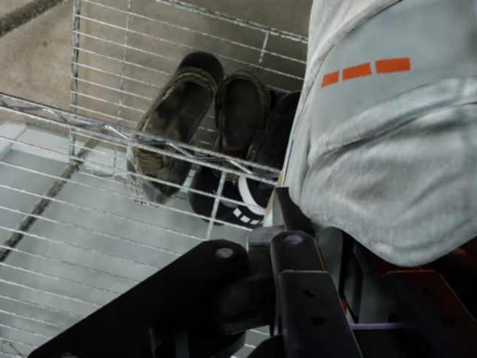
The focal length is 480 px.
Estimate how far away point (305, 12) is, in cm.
93.0
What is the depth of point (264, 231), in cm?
14.2
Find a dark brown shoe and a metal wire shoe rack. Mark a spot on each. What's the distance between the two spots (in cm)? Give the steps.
Dark brown shoe: at (200, 70), depth ≈ 80.3 cm
Metal wire shoe rack: at (52, 192), depth ≈ 92.7 cm
Difference across the image ≈ 35.9 cm
Depth difference = 92.7 - 80.3 = 12.4 cm
Total distance = √(difference across the image² + depth difference²) = √(35.9² + 12.4²) = 38.0 cm
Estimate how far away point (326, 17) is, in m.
0.143
